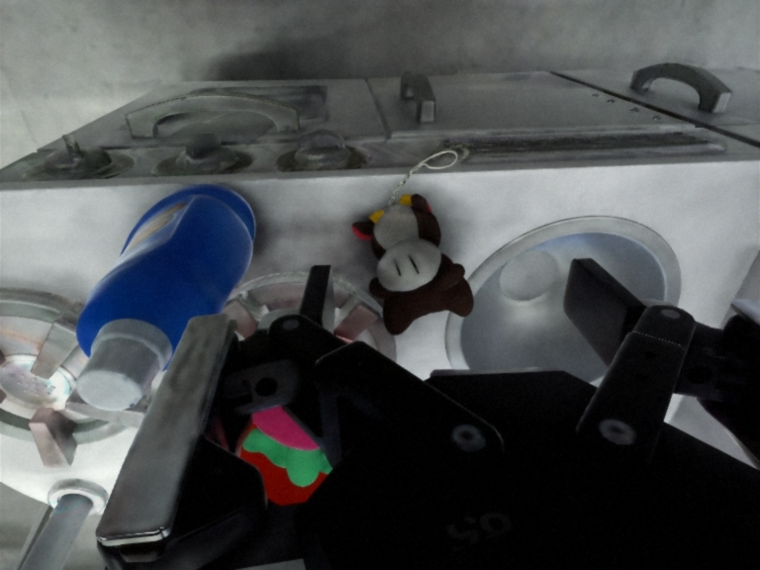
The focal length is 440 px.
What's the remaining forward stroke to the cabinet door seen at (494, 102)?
29.6 centimetres

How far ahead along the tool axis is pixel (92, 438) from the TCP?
8.3 centimetres

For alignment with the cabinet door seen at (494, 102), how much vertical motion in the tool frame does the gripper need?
Up: 3.4 centimetres

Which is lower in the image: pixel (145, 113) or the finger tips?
The finger tips

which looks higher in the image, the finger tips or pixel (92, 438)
The finger tips

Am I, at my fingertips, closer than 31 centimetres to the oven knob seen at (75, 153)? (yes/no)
Yes

